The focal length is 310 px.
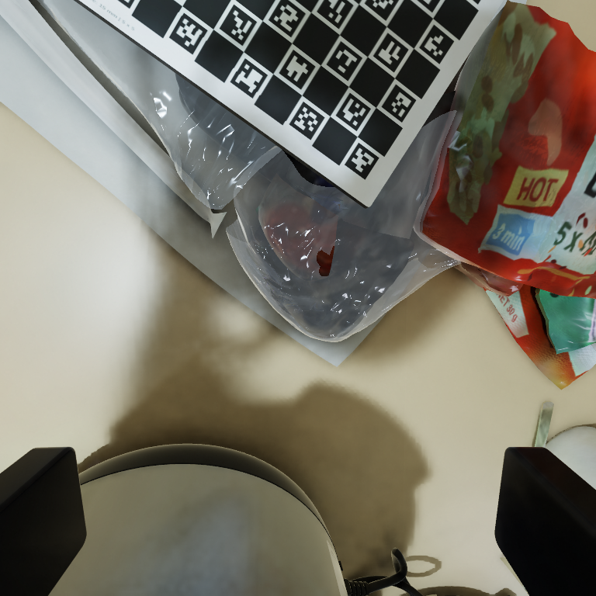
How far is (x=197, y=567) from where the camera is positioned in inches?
6.36

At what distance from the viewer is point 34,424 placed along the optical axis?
25.6cm

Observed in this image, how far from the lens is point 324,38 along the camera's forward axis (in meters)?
0.18

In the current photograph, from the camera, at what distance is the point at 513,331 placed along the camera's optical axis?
0.30 m

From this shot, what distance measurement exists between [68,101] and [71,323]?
15.6 cm

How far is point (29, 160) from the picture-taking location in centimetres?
21.5

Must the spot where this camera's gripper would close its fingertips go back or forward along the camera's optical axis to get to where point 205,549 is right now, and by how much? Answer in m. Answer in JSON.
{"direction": "forward", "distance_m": 0.100}

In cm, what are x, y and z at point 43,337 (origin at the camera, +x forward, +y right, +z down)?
(24.2, -19.6, 3.0)

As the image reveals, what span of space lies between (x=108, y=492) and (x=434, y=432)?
28.4 centimetres

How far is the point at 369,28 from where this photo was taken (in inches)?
7.22

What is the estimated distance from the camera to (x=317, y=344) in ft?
0.88

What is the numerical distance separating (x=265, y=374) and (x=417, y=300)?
0.15 metres

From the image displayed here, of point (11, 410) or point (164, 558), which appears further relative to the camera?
point (11, 410)

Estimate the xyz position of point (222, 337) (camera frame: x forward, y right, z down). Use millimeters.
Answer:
(262, -63, 33)

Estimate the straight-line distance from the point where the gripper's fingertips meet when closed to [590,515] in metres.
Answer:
0.05

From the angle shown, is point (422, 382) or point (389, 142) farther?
point (422, 382)

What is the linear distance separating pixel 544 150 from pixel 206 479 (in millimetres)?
311

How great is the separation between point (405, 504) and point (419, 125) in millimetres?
354

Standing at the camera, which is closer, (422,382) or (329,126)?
(329,126)

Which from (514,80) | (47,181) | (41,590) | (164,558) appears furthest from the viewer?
(47,181)

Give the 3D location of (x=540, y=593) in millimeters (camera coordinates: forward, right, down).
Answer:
(50, 39, 47)

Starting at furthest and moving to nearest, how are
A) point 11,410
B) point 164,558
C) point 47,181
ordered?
1. point 11,410
2. point 47,181
3. point 164,558

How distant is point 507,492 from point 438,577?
1.430 feet

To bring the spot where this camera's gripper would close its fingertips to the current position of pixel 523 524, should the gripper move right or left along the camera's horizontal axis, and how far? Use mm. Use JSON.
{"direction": "right", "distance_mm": 40}

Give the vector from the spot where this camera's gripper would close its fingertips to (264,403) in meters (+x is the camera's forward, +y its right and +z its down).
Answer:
(0.210, -0.029, 0.058)

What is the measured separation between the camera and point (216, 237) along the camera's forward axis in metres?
0.24

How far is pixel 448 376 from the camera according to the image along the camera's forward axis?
304 mm
